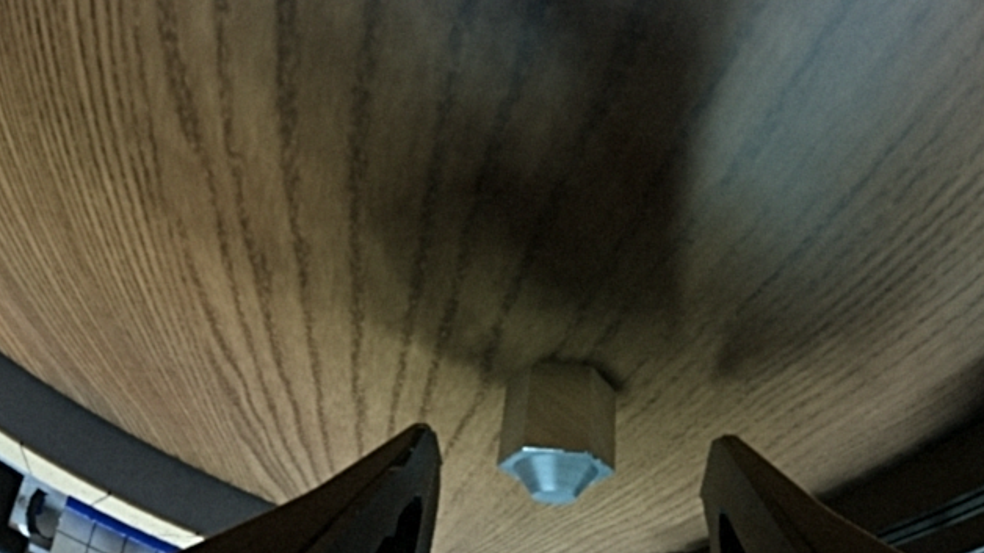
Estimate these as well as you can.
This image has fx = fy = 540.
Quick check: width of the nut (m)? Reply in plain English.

Edge to edge, the nut spans 0.025 meters.

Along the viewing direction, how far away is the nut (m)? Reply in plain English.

In this image, the depth of the nut is roughly 0.101 meters.

